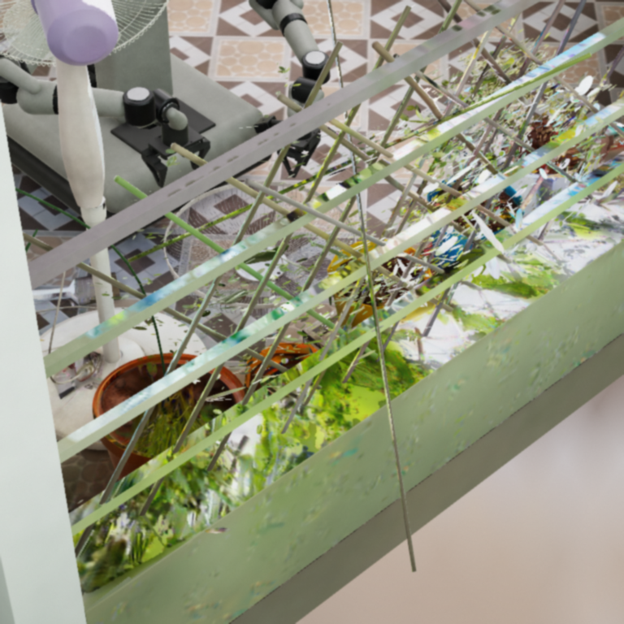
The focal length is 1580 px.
please estimate depth for the surface at (158, 80)
I need it in metres. Leave out the unit.
3.7

The surface at (171, 336) farther than the surface at (75, 14) by? I need it in metres. Leave out the unit.
0.7

Find the distance between the surface at (45, 103) and the surface at (75, 14). I need it in metres. Leave out the unit.
0.5

Compute the depth of the surface at (84, 393) in camera coordinates. I need it in metres. Leave out the unit.
3.3

Estimate the distance from the camera to the surface at (45, 103). I need it in metres. Leave out the unit.
3.2

